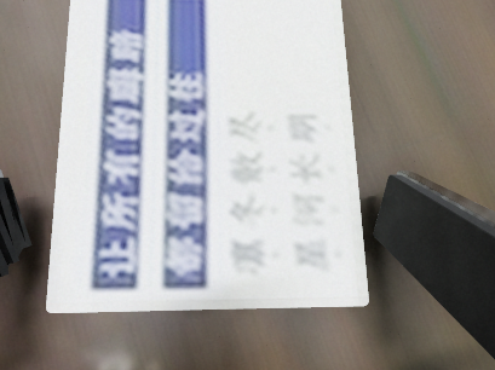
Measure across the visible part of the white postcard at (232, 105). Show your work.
Physical size ≈ 9.3 cm
Edges: (62, 105), (350, 105)
Apparent size = 350 - 62 = 288 px
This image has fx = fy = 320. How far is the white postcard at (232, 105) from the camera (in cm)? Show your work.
Distance from the camera = focal length * physical size / apparent size = 320 * 9.3 / 288 = 10.3 cm
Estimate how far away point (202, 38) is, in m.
0.107
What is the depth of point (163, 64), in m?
0.104
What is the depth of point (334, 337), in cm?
9.6
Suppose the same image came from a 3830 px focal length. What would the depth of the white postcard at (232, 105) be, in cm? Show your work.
Distance from the camera = focal length * physical size / apparent size = 3830 * 9.3 / 288 = 123.7 cm
